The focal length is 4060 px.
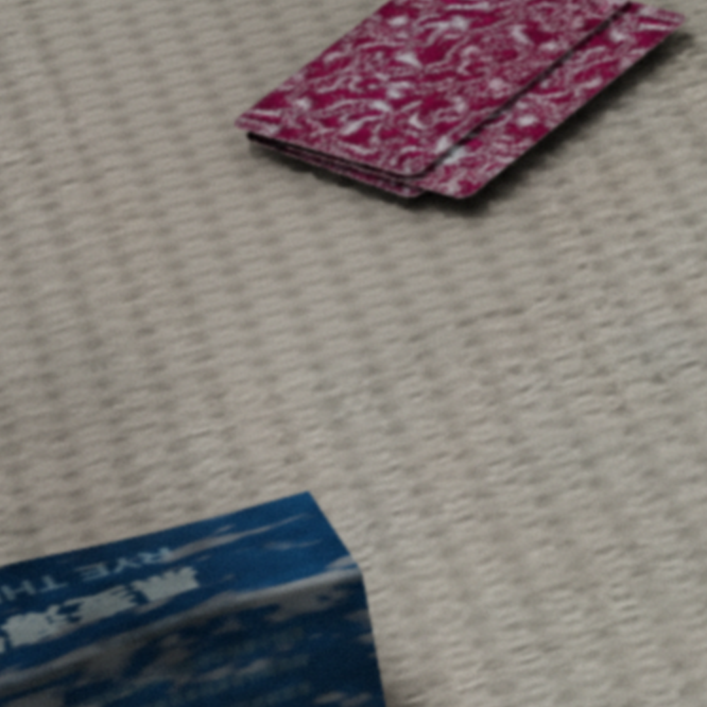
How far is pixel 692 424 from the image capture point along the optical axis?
2.720 ft

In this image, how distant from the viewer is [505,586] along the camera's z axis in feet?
2.609

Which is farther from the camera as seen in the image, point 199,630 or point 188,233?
point 188,233

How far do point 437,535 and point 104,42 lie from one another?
238mm

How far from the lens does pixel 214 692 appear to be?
0.720 meters

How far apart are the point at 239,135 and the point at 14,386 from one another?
104 millimetres

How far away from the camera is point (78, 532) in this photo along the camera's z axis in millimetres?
837

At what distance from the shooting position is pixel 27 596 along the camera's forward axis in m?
0.734

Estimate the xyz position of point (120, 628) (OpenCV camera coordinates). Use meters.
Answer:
(-0.041, 0.048, 0.712)

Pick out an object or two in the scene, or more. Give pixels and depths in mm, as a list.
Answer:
- playing card [517, 137]: 923 mm
- pink playing cards [460, 33]: 962 mm

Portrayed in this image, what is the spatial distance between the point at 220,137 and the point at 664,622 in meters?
0.229

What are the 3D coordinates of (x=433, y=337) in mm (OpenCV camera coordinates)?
(17, -3, 874)

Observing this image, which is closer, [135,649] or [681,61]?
[135,649]

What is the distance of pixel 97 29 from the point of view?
1014 mm

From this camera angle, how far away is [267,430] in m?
0.856

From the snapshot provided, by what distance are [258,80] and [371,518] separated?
0.613 feet

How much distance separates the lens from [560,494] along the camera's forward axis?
32.18 inches
